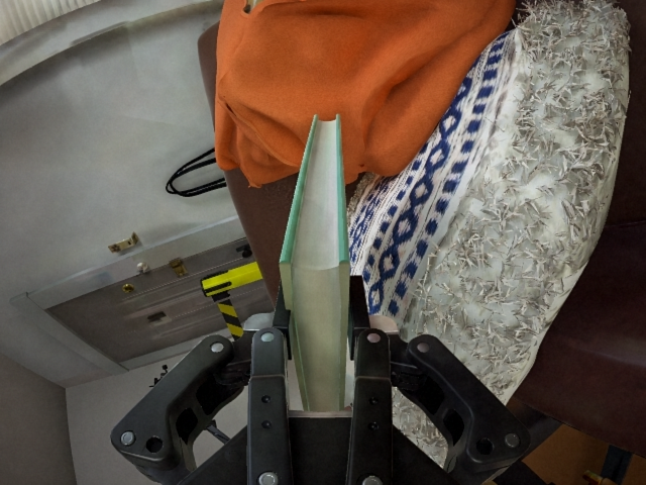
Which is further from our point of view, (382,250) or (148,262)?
(148,262)

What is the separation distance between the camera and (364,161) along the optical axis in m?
0.43

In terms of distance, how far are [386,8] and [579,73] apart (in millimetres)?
228

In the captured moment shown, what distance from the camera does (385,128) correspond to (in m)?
0.36

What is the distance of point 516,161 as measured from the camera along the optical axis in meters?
0.22

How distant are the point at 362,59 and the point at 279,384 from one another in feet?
1.23

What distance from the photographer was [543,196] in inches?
7.96

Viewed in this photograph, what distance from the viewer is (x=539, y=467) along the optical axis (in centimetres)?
103.6

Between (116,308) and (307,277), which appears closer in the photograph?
(307,277)

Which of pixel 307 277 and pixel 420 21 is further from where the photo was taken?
pixel 420 21

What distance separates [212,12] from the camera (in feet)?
2.51

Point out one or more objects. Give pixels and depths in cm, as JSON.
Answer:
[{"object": "teal book", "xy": [315, 275], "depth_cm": 12.6}, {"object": "barrier post", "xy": [230, 278], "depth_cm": 105.5}]

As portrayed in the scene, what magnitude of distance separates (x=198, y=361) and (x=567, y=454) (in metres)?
1.54

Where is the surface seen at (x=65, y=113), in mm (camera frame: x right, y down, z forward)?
(-830, -414, 759)

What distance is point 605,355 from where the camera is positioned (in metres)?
0.17

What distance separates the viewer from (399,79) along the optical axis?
0.33m

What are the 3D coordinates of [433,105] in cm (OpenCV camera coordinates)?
(12.0, -14.9, 31.9)

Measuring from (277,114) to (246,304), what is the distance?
71.13 inches
